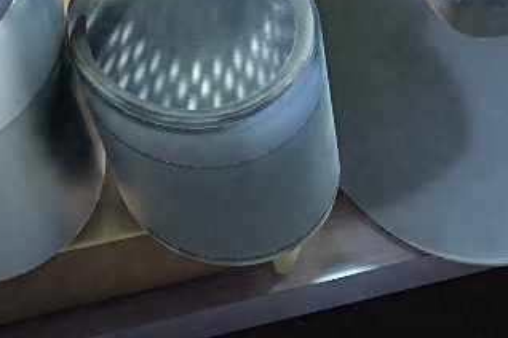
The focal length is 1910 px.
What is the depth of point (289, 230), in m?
0.745
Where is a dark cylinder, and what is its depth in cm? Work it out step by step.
Location: (213, 129)
Edge pixels: (99, 135), (324, 52)
Apparent size = sqrt((324 - 99)^2 + (135 - 52)^2) = 240 px
Actual size ≈ 9.2 cm
Depth = focal length * actual size / apparent size = 1910 * 9.2 / 240 = 73.2 cm
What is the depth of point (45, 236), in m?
0.746
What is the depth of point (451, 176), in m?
0.833
